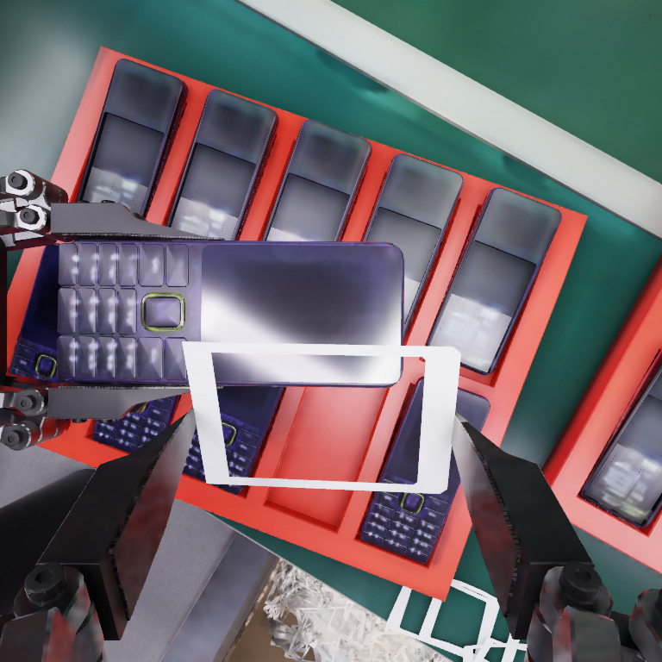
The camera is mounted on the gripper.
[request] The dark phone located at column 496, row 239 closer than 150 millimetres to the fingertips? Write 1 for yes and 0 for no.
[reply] 0
